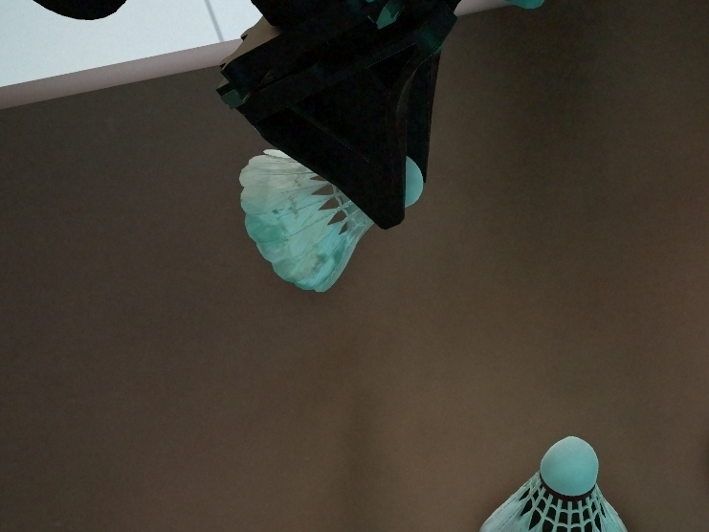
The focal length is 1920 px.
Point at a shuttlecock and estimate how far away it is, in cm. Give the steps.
Location: (291, 216)
Endpoints: (243, 189), (349, 258)
Size in pixels = √((349 - 243)² + (258 - 189)²) = 126 px
True size ≈ 5.4 cm
Distance = focal length · true size / size in pixels = 1920 · 5.4 / 126 = 82.3 cm
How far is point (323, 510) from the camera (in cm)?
80.0
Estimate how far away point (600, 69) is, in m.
0.957
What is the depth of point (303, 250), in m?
0.809
